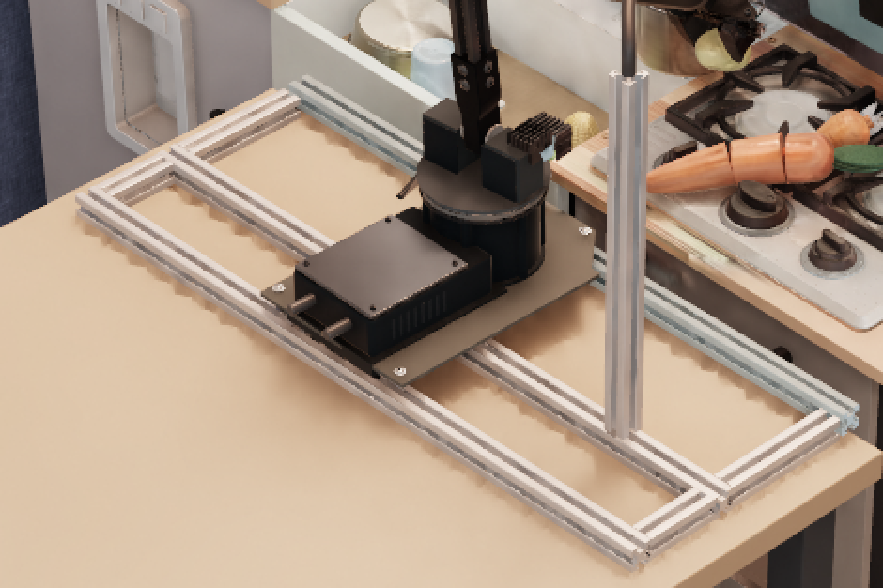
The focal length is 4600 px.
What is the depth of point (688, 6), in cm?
315.0
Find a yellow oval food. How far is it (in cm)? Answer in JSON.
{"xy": [714, 57], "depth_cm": 356.9}
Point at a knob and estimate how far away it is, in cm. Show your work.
Location: (771, 203)
Edge pixels: (731, 195), (784, 221)
Size in pixels = sqrt((784 - 731)^2 + (221 - 195)^2) = 59 px
Real size ≈ 4.7 cm
Distance = focal length * real size / size in pixels = 4600 * 4.7 / 59 = 366.4 cm
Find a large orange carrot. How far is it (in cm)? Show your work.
Location: (750, 153)
Edge pixels: (771, 135), (775, 184)
Size in pixels = sqrt((775 - 771)^2 + (184 - 135)^2) = 49 px
Real size ≈ 3.7 cm
Distance = focal length * real size / size in pixels = 4600 * 3.7 / 49 = 347.3 cm
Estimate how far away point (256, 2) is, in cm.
379.1
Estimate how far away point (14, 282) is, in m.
3.464
